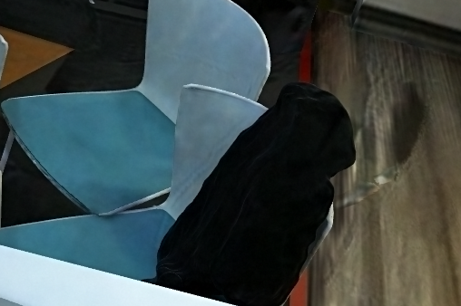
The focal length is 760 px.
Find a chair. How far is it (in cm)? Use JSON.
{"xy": [105, 175], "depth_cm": 177.3}
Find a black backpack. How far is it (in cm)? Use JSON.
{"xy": [305, 142], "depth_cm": 129.3}
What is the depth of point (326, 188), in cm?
127.2
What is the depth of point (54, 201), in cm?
238.8
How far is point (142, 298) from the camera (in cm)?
113.4
